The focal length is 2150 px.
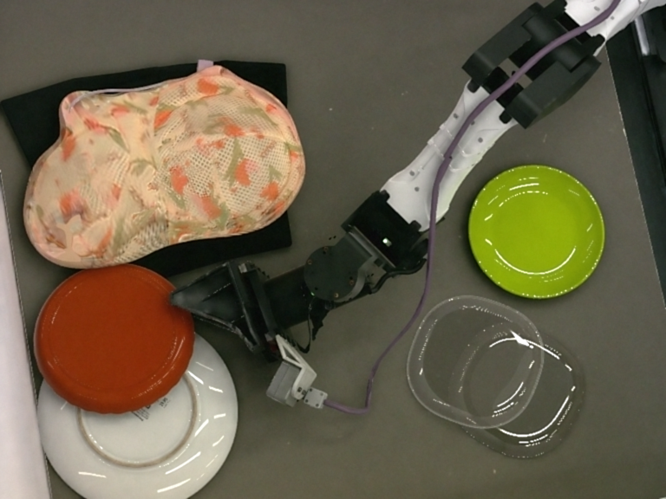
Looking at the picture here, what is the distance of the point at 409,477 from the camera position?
92.15 inches

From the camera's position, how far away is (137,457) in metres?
2.300

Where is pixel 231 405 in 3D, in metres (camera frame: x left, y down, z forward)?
(0.110, 0.170, 2.336)

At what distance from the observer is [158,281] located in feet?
7.659

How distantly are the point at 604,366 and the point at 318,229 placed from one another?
0.352 meters

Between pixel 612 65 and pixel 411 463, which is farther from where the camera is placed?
pixel 612 65

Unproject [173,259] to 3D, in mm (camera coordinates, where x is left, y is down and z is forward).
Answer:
(175, 11, 2367)

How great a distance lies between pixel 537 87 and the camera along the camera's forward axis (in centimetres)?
213.8

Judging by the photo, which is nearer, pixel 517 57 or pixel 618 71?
pixel 517 57

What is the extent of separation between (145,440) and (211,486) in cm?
8.8

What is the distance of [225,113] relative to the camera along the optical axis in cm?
238.4

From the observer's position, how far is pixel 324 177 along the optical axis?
2416mm

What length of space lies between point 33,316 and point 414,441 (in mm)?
438

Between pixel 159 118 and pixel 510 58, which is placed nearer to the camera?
pixel 510 58

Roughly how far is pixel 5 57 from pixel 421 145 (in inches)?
18.83

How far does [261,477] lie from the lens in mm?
2330

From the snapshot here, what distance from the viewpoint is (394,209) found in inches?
91.26
